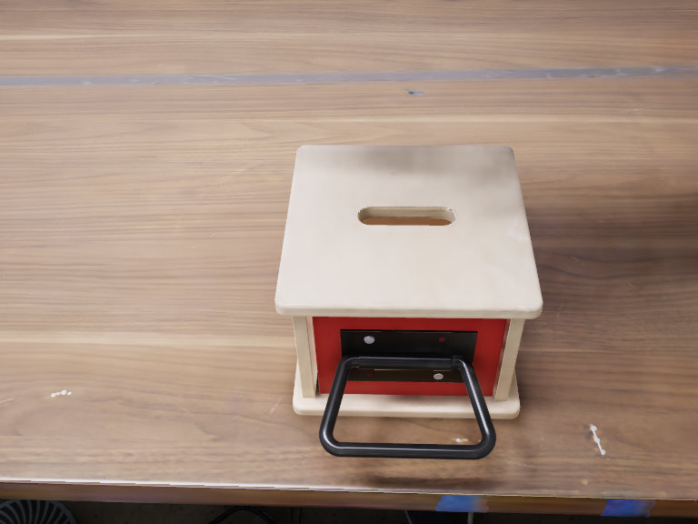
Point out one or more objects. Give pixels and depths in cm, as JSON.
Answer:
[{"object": "light wooden box", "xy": [495, 254], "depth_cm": 42.8}, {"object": "drawer", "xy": [426, 346], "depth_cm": 44.0}]

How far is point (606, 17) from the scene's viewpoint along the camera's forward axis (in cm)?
85.3

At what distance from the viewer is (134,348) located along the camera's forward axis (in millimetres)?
528

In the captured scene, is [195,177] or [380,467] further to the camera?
[195,177]

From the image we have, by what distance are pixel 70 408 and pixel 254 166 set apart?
279mm

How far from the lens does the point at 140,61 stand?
2.670 ft

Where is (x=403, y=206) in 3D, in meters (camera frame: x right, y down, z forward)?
(0.035, -0.035, 0.460)

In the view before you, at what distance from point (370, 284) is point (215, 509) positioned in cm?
107.7

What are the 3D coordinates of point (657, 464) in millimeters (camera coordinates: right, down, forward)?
(191, 125, 452)

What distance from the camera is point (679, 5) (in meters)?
0.868

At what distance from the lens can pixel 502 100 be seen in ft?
2.422

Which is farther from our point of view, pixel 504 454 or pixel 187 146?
pixel 187 146

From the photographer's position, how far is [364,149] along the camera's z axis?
0.503m

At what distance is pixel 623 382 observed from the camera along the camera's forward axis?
1.624 ft

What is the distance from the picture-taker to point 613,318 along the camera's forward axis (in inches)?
21.04

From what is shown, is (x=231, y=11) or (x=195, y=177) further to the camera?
(x=231, y=11)

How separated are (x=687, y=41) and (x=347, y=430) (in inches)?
24.28

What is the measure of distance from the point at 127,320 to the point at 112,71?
0.371 meters
